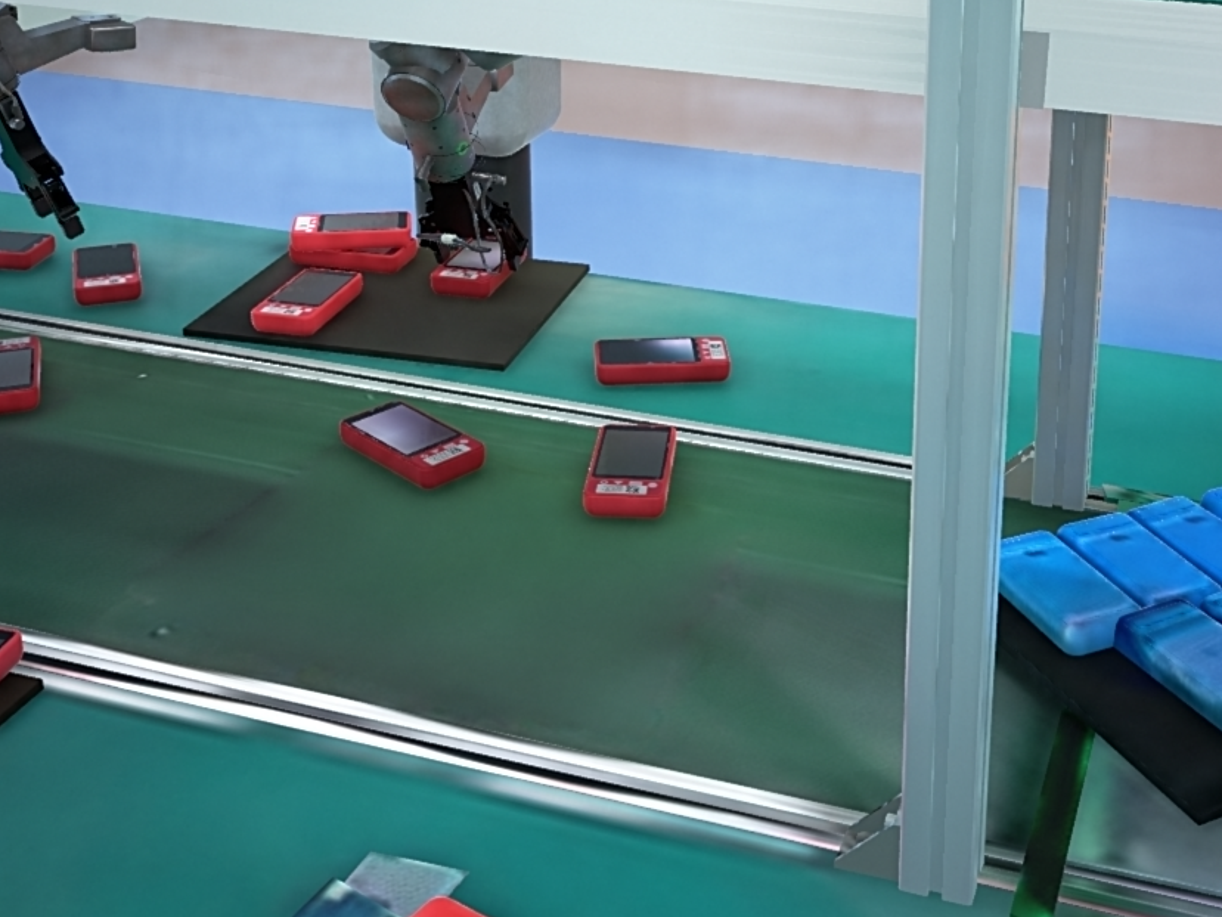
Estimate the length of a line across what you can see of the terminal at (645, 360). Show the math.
Real size ≈ 12.1 cm
Edges: (594, 362), (730, 358)
Size in the image = √((730 − 594)² + (362 − 358)²) = 136 px
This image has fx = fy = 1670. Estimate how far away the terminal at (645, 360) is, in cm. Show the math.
Depth = focal length × real size / size in the image = 1670 × 12.1 / 136 = 148.6 cm
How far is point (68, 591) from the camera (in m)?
1.160
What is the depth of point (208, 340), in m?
1.573
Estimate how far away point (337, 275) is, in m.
1.656
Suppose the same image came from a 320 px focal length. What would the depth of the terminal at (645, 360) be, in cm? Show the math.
Depth = focal length × real size / size in the image = 320 × 12.1 / 136 = 28.5 cm
